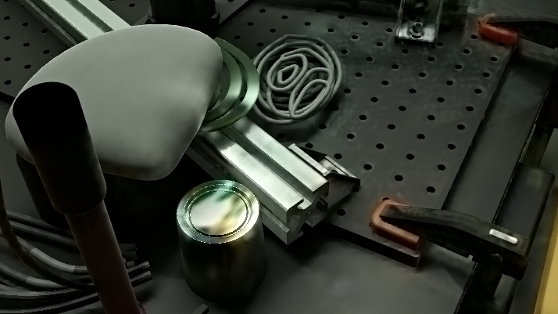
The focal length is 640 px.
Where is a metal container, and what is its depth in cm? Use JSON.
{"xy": [232, 223], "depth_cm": 40.2}
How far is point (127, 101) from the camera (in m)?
0.421
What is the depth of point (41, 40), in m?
0.625
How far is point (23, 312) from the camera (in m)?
0.410
